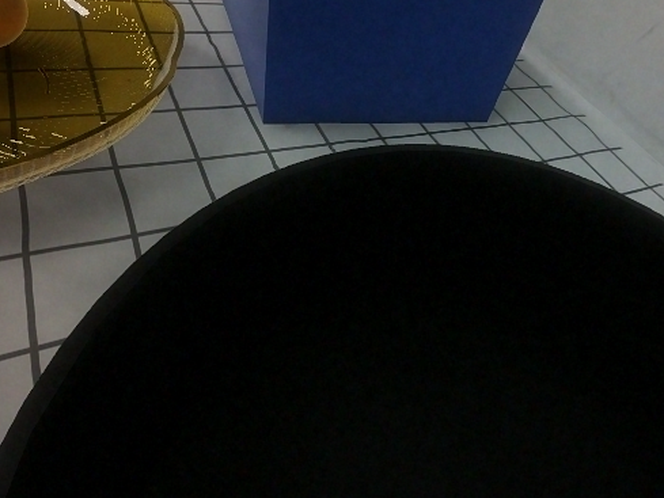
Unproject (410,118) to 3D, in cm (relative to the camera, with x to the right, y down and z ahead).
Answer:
(5.9, -9.6, 32.8)

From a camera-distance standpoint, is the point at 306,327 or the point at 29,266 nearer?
the point at 306,327

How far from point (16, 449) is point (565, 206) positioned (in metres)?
0.17

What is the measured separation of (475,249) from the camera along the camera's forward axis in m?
0.19

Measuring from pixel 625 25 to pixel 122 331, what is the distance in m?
0.47

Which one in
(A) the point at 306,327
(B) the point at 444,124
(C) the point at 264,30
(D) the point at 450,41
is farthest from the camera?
(B) the point at 444,124

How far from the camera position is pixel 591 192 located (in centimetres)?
15.4

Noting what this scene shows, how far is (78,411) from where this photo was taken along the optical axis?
0.316 ft

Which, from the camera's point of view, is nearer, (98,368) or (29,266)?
(98,368)

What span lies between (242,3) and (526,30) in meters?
0.19

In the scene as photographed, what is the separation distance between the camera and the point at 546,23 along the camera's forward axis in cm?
45.4

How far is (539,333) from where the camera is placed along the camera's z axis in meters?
0.19

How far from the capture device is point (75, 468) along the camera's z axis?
10.2 cm

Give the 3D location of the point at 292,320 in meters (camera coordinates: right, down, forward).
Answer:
(-0.014, 0.027, 0.179)

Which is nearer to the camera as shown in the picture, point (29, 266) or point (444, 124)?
point (29, 266)

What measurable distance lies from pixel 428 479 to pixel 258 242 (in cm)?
9.4

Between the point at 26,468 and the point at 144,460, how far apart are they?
2.63 inches

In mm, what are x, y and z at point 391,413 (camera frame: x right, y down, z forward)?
(22, 58, 160)

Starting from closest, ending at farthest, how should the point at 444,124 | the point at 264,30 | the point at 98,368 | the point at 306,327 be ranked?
the point at 98,368, the point at 306,327, the point at 264,30, the point at 444,124

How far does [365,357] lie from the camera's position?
0.565ft

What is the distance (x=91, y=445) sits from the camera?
0.11 metres

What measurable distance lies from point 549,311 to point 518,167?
79mm

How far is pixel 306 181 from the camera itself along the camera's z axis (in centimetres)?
13.8
